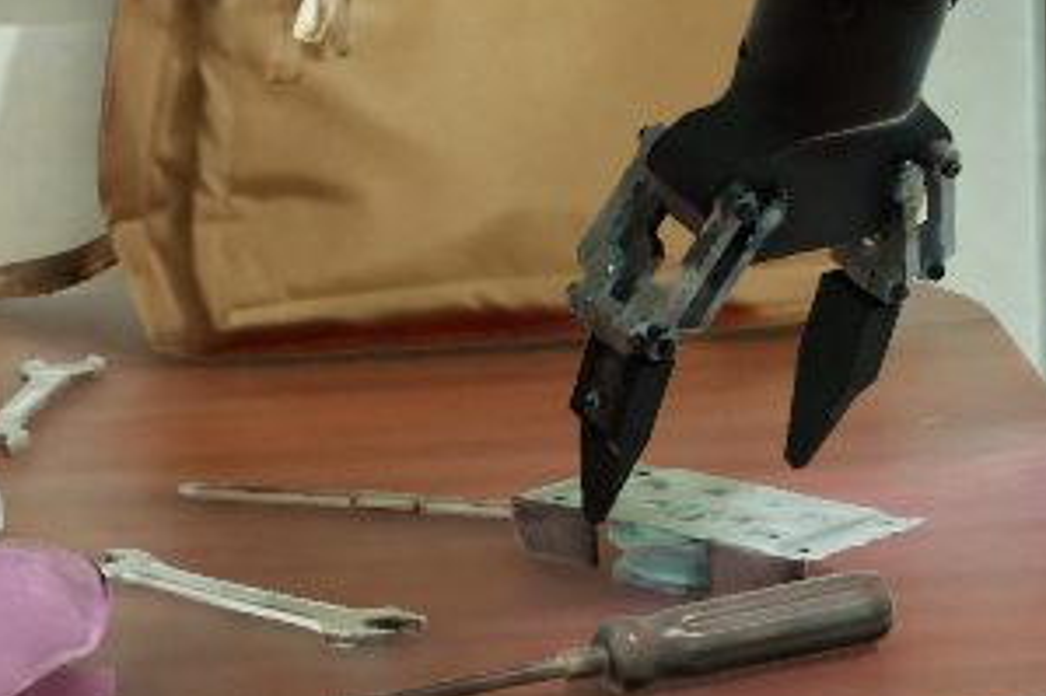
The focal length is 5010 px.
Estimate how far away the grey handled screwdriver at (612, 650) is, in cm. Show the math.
True size ≈ 2.0 cm
Opposite edges: (606, 619), (621, 695)
Size in pixels = √((621 − 606)² + (695 − 619)²) = 77 px
Depth = focal length × true size / size in pixels = 5010 × 2.0 / 77 = 130.1 cm
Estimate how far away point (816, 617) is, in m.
1.287
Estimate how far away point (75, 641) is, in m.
1.257
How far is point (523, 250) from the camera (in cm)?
165.6
